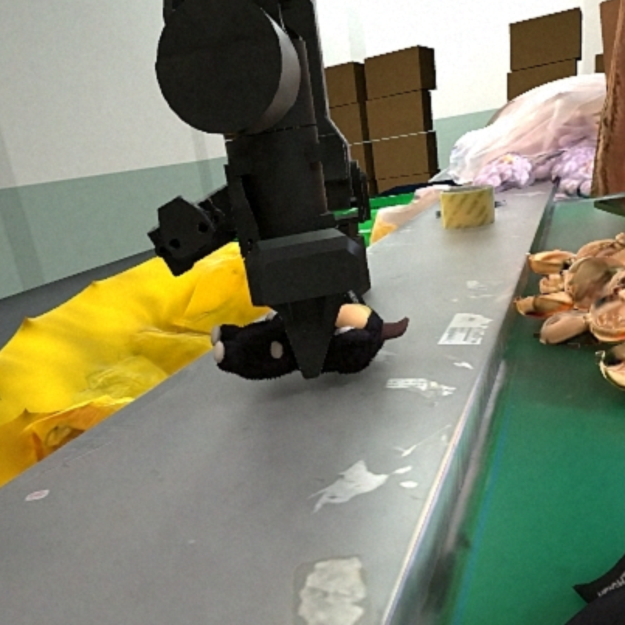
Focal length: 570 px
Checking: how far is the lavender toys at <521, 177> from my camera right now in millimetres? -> Its depth is about 1323 mm.
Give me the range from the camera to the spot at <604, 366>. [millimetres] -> 383 mm from the camera.
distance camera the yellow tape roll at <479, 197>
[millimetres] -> Close to 929 mm.
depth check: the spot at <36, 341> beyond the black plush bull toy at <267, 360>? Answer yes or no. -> Yes.
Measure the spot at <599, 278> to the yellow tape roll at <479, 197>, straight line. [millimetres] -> 452 mm or so.
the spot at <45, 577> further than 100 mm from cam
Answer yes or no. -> Yes.
